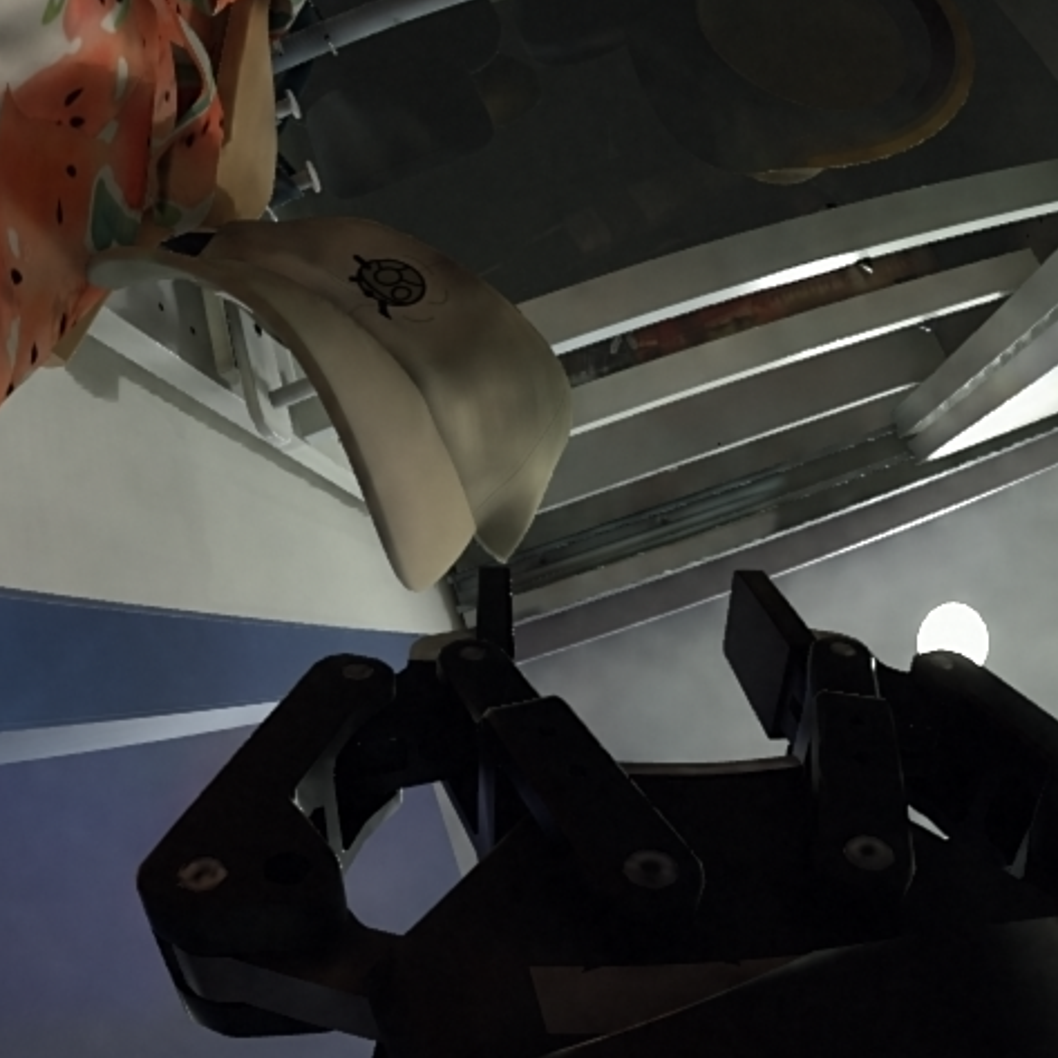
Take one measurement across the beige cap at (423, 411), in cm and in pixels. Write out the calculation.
Physical span: about 16.6 cm
Edges: (226, 221), (534, 518)
Span in the image = sqrt((534 - 226)^2 + (518 - 221)^2) = 428 px
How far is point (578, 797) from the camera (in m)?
0.08
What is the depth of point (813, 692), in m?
0.11
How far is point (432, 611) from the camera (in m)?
0.94
